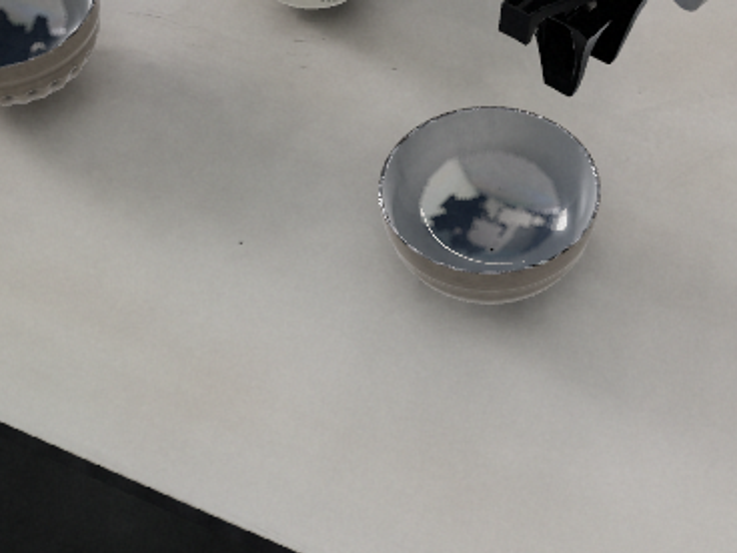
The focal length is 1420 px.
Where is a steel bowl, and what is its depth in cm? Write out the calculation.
Position in the image: (537, 207)
Opposite edges: (380, 205), (598, 205)
Apparent size = 598 - 380 = 218 px
Physical size ≈ 14.0 cm
Depth = focal length · physical size / apparent size = 1420 · 14.0 / 218 = 91.2 cm
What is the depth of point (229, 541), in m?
1.669
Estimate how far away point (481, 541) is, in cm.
83.6
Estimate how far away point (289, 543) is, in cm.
83.4
